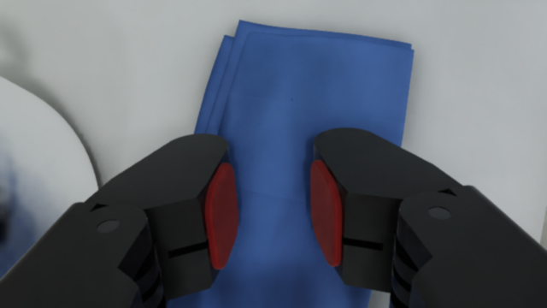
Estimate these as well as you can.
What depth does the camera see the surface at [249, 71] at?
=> 211 millimetres.
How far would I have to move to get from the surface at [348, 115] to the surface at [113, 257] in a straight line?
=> 125 millimetres.
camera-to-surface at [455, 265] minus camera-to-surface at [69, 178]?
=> -78 millimetres.
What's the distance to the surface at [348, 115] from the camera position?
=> 198 millimetres.
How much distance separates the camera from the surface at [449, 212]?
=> 117 millimetres.
